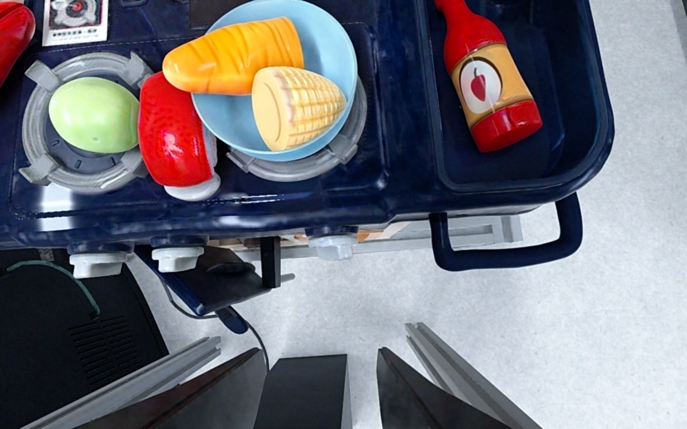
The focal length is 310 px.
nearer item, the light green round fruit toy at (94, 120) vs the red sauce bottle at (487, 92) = the light green round fruit toy
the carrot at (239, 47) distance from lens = 4.9 inches
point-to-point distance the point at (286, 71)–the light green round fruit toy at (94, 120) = 3.3 inches
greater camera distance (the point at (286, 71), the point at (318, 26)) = the point at (318, 26)
